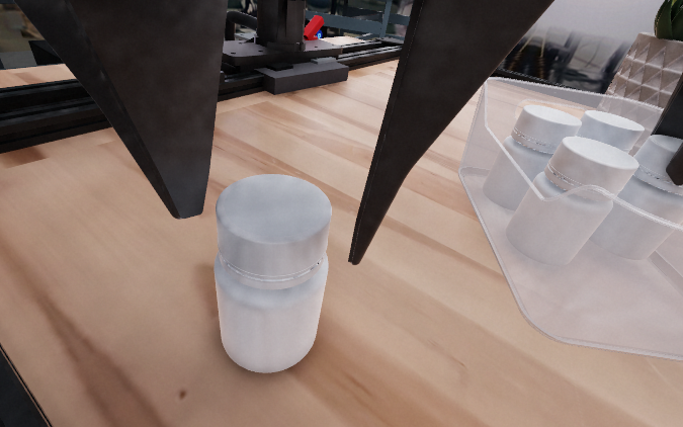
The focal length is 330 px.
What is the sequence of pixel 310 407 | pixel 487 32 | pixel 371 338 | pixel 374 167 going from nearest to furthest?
1. pixel 487 32
2. pixel 374 167
3. pixel 310 407
4. pixel 371 338

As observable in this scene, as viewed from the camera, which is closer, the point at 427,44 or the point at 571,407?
the point at 427,44

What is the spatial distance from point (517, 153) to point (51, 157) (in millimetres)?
333

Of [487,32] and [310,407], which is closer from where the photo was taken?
[487,32]

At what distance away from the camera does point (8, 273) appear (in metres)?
0.152

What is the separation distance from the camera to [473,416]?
0.449 ft

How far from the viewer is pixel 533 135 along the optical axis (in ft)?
0.751

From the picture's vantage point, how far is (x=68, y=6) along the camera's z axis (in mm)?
51

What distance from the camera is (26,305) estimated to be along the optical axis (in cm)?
14.2

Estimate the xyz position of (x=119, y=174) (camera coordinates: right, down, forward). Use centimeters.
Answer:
(-15.4, -2.8, 22.5)

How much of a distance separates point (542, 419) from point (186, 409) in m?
0.141

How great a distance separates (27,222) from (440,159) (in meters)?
0.311

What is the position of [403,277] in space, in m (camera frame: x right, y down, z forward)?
(0.035, 0.036, 0.190)

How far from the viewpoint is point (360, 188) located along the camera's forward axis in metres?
0.258

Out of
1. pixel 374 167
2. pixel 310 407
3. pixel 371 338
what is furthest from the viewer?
pixel 371 338

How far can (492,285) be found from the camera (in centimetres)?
19.7

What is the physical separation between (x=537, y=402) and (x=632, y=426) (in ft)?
0.128

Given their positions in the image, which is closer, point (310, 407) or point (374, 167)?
point (374, 167)

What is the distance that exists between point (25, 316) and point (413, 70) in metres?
0.183

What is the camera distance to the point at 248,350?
0.412 feet

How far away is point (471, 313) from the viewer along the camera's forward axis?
178 mm

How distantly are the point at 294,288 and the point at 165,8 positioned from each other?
8.5 centimetres

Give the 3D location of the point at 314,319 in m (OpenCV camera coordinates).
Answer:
(-0.011, 0.041, 0.130)
